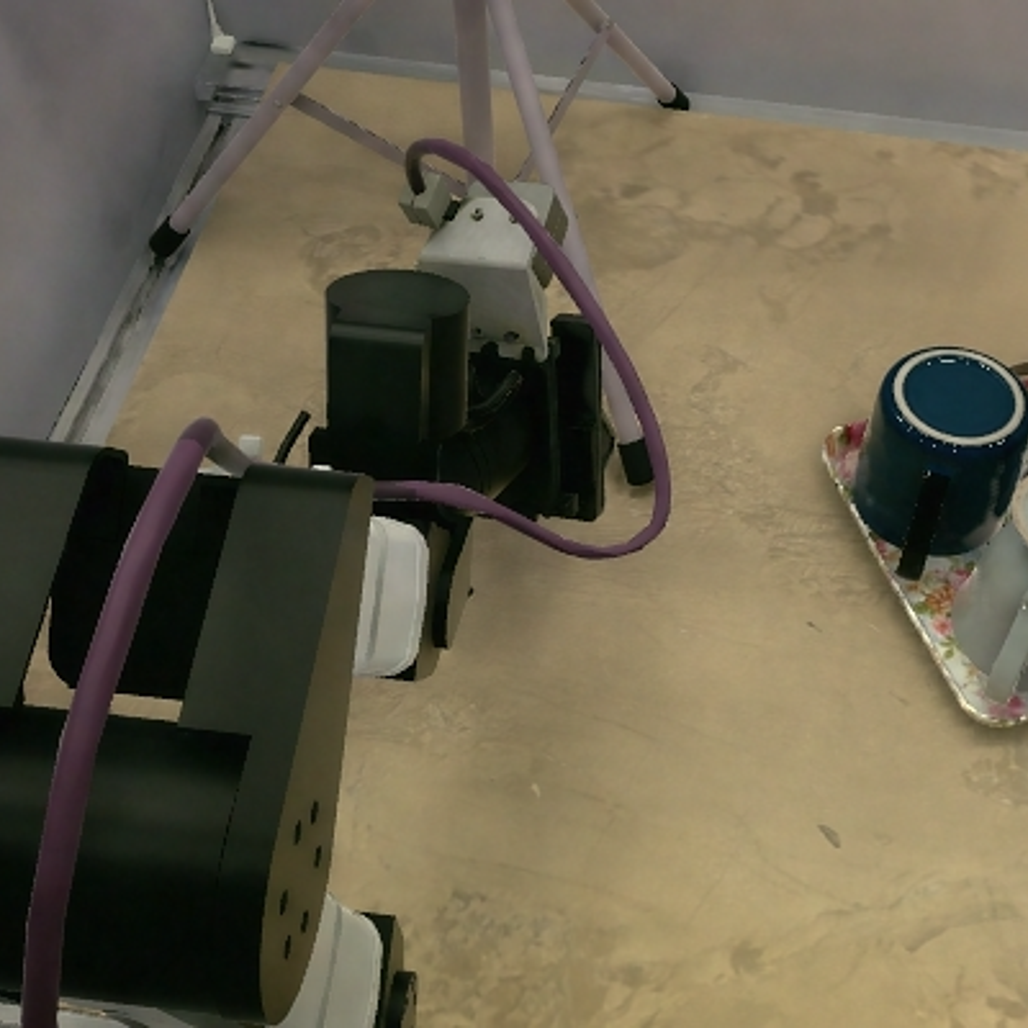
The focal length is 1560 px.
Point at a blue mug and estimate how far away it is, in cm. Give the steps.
Location: (962, 453)
Edges: (902, 579), (974, 350)
Apparent span = √((974 − 902)² + (579 − 350)²) = 240 px
Physical span ≈ 13.3 cm
Depth = focal length × physical span / apparent span = 1560 × 13.3 / 240 = 86.5 cm
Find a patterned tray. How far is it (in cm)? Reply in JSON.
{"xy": [844, 443], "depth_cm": 91.9}
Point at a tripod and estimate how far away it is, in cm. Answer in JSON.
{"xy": [528, 101], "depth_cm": 85.6}
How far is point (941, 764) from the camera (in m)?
0.80
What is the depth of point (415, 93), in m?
1.13
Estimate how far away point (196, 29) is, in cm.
114.4
